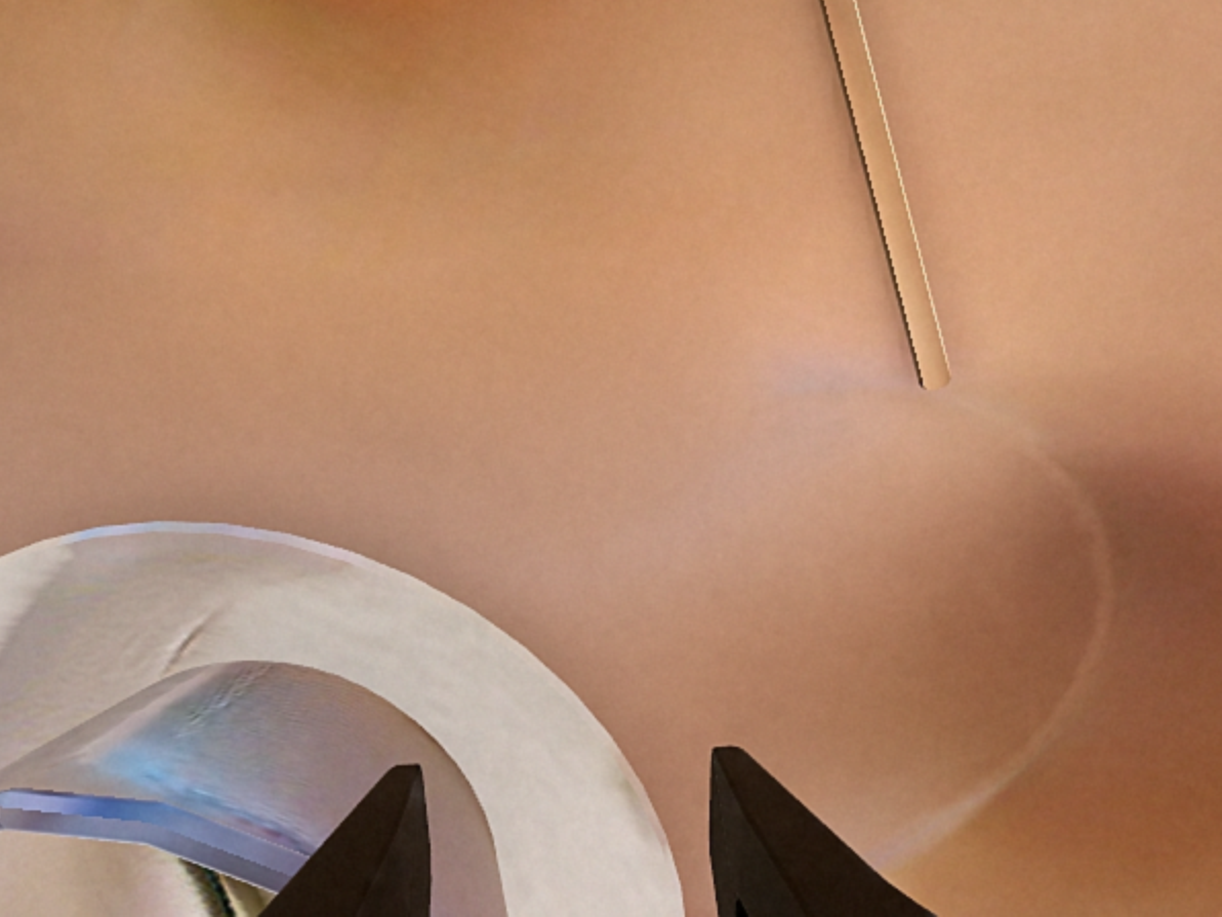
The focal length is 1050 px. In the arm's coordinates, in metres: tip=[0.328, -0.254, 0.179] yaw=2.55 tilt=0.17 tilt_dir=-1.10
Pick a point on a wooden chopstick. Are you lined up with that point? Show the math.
Wooden chopstick: pixel (839, 23)
Going straight down, the gripper lands at: (630, 473)
Offset right in the picture ~ 0.036 m
Offset up in the picture ~ 0.081 m
Picture right, in the arm's axes = (cos(yaw), sin(yaw)) = (cos(2.55), sin(2.55)) = (-0.830, 0.558)
Picture up, in the arm's axes = (-sin(yaw), cos(yaw)) = (-0.558, -0.830)
Move = offset right * picture right + offset up * picture up = 0.036 * (-0.830, 0.558) + 0.081 * (-0.558, -0.830) = (-0.075, -0.047) m
Goal = tip + move = (0.328, -0.254) + (-0.075, -0.047) = (0.253, -0.301) m
Length of the move = sqrt((-0.075)**2 + (-0.047)**2) = 0.089 m
Lined up (within 0.02 m)? 0.089 >= 0.02, so no
